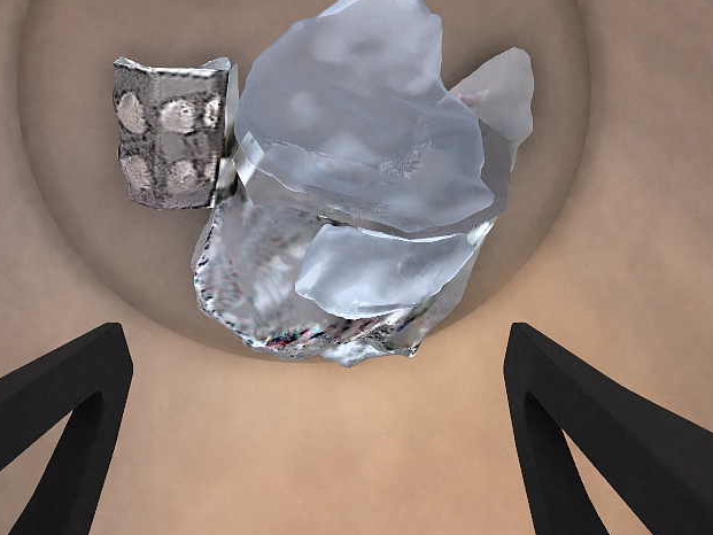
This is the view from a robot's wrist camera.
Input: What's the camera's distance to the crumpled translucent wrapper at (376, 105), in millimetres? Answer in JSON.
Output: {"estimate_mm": 158}
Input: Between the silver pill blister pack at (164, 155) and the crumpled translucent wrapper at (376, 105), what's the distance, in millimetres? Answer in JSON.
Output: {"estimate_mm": 63}
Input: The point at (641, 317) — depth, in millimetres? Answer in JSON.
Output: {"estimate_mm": 176}
